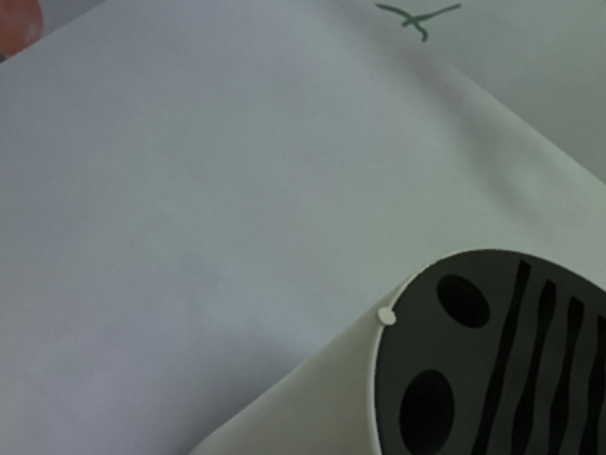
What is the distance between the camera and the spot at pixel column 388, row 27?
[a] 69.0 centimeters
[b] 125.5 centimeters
[a]
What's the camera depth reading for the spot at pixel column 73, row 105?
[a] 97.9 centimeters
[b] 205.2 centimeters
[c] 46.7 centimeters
[c]
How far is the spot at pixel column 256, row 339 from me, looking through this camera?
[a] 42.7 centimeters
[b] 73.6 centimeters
[a]
